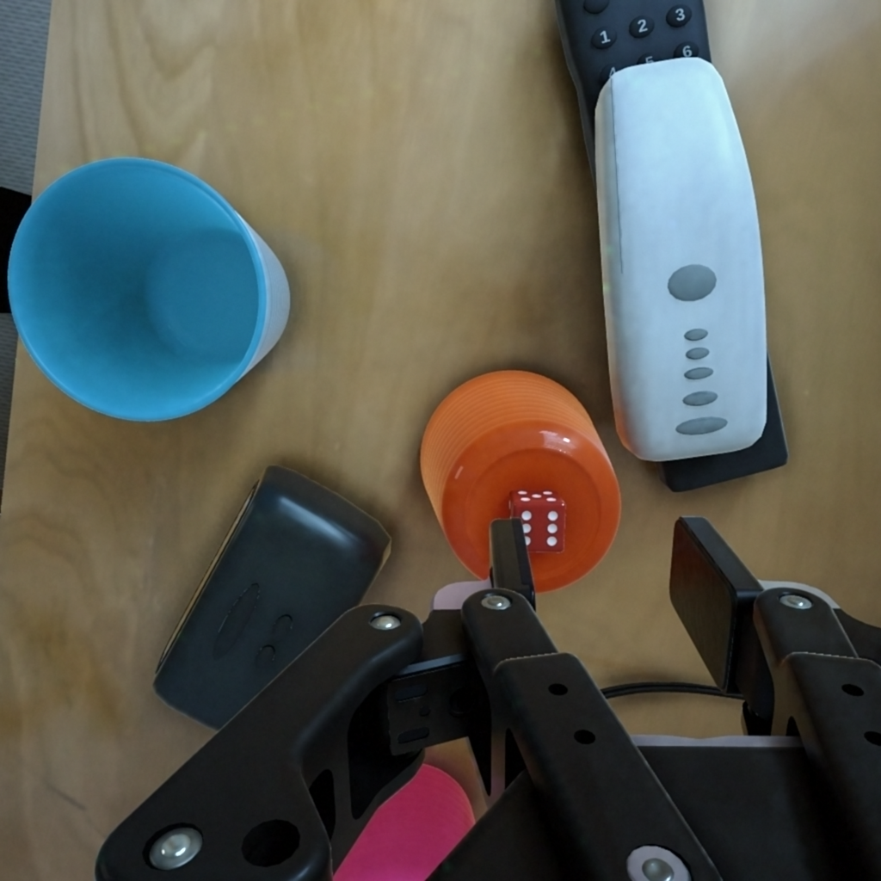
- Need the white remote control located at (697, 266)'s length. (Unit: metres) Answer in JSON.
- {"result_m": 0.132}
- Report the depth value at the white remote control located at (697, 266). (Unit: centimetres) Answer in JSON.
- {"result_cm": 23.3}
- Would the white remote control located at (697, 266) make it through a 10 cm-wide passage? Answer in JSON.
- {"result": true}
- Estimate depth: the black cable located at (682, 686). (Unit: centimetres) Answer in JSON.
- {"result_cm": 32.3}
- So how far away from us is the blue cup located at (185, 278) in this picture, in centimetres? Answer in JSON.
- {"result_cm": 29.0}
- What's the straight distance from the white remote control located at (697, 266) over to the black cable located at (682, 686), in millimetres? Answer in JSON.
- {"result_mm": 193}
